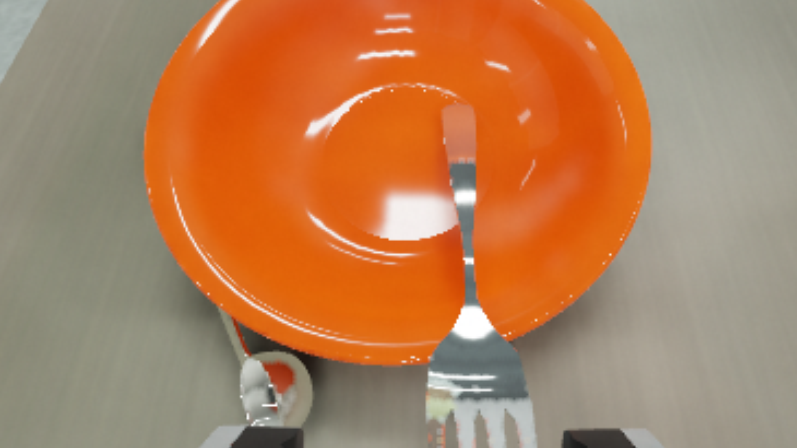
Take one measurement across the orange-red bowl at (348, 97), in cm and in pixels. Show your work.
Physical size ≈ 16.8 cm
Opposite edges: (144, 150), (652, 150)
Size in the image = 652 - 144 = 508 px
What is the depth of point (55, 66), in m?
0.232
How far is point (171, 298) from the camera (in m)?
0.177
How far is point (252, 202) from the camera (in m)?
0.164
